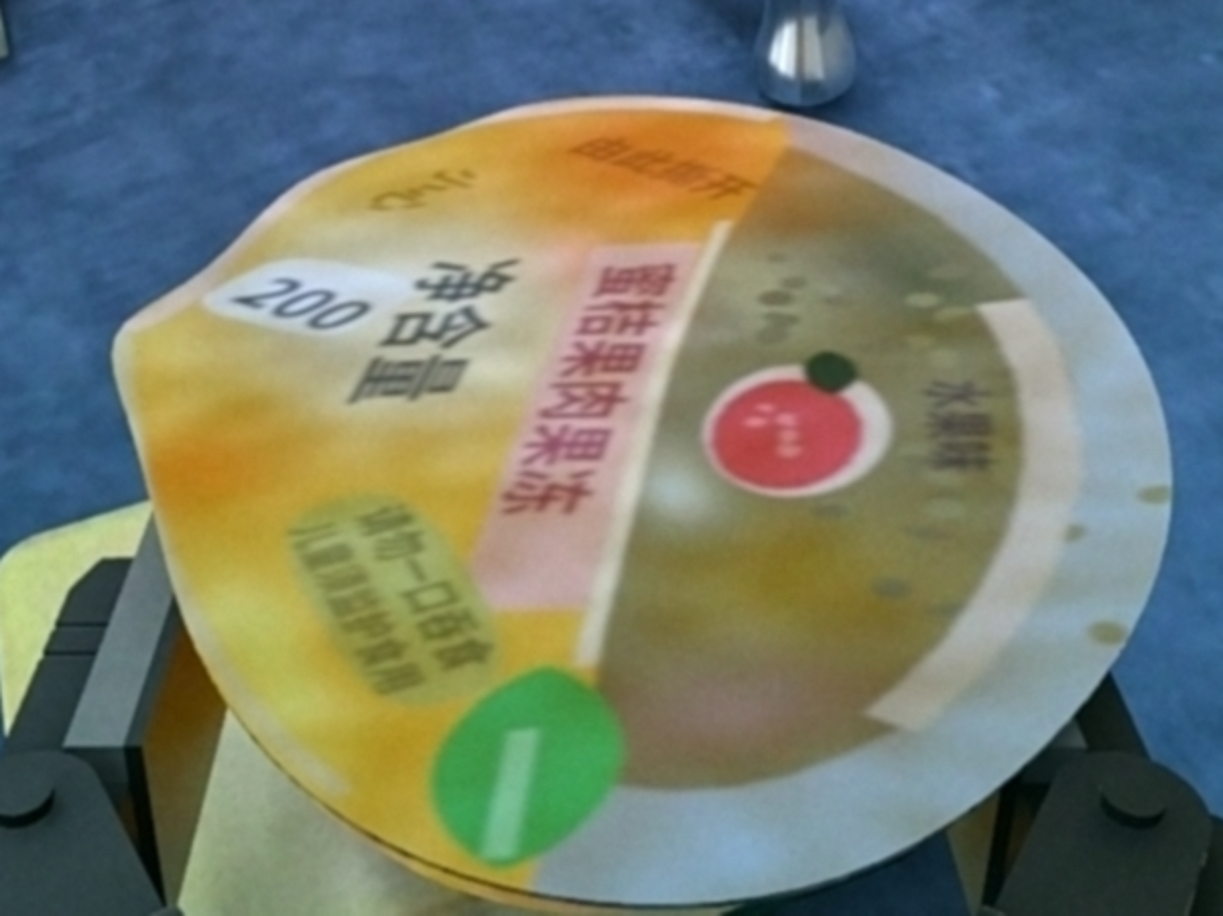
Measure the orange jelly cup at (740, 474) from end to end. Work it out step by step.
Real size ≈ 9.5 cm
Edge pixels: (195, 647), (1137, 349)
Size in pixels = √((1137 − 195)² + (647 − 349)²) = 988 px
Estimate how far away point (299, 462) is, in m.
0.148
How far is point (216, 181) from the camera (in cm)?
31.8
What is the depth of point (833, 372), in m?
0.157
